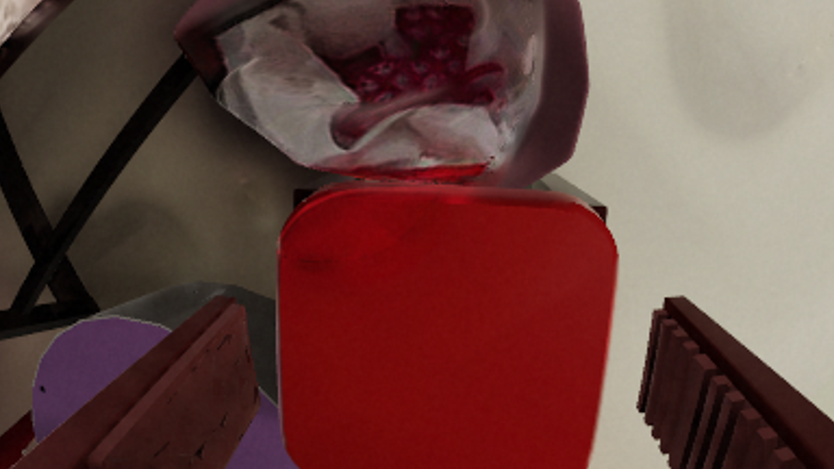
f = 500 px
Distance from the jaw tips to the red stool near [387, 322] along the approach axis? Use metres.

0.297 meters

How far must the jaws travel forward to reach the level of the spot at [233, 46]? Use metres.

0.380 meters

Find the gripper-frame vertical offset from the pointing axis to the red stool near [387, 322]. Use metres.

down by 0.140 meters

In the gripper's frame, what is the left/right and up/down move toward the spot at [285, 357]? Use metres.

left by 0.142 meters, then down by 0.177 meters

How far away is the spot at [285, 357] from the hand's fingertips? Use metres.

0.371 meters

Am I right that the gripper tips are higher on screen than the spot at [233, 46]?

no

